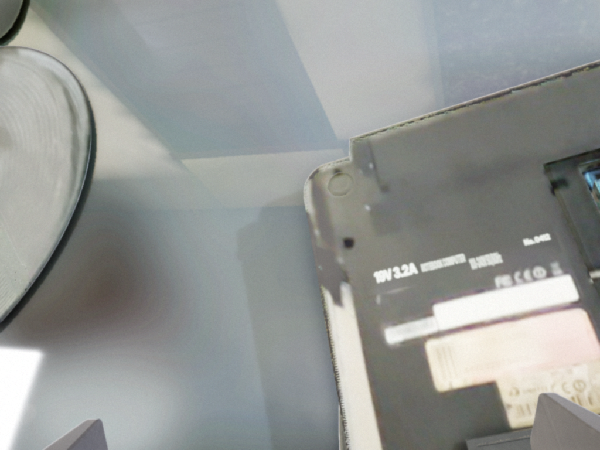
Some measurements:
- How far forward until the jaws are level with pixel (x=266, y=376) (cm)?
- about 16.8 centimetres
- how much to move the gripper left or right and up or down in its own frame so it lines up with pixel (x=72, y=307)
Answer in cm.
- left: 16.7 centimetres; down: 12.1 centimetres
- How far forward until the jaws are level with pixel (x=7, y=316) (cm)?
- about 25.9 centimetres
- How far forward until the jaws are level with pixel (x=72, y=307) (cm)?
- about 24.7 centimetres
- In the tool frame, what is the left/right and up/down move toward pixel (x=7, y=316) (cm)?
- left: 22.3 centimetres; down: 13.6 centimetres
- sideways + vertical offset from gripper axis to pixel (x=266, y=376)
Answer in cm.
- left: 2.2 centimetres; down: 12.1 centimetres
